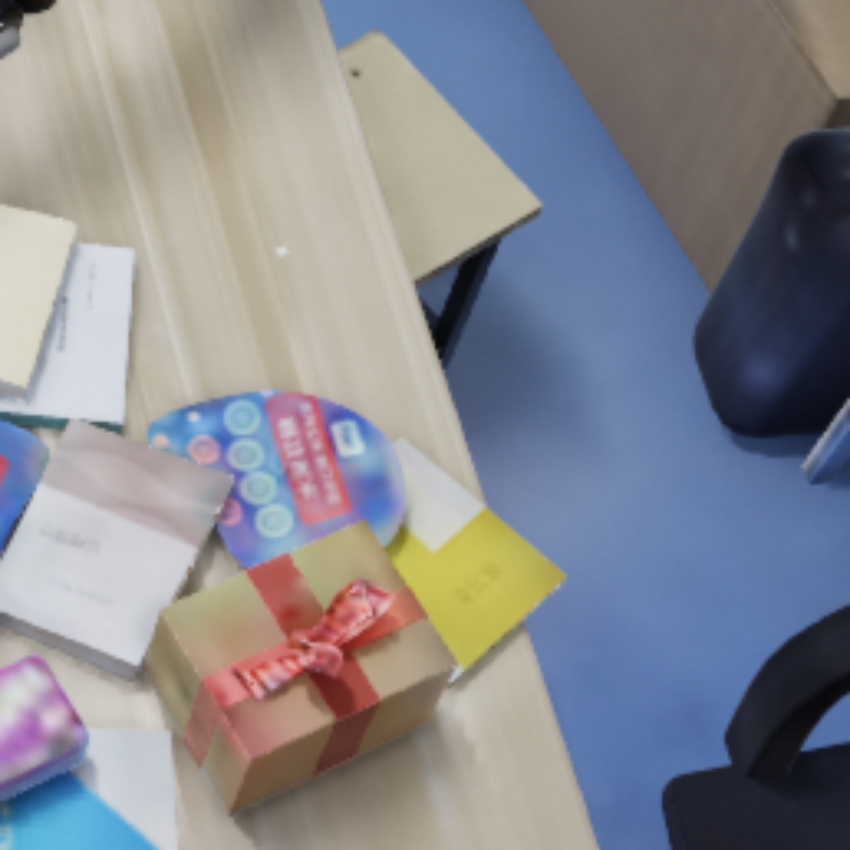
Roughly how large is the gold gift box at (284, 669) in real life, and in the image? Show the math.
Real size ≈ 23.9 cm
Edges: (171, 724), (421, 605)
Size in the image = √((421 − 171)² + (724 − 605)²) = 277 px
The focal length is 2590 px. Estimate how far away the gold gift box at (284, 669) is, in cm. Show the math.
Distance = focal length × real size ÷ size in the image = 2590 × 23.9 ÷ 277 = 223.5 cm
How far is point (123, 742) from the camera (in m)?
2.25
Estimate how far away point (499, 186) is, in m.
2.94
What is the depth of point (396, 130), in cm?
296.7
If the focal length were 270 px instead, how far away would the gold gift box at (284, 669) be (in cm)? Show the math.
Distance = focal length × real size ÷ size in the image = 270 × 23.9 ÷ 277 = 23.3 cm
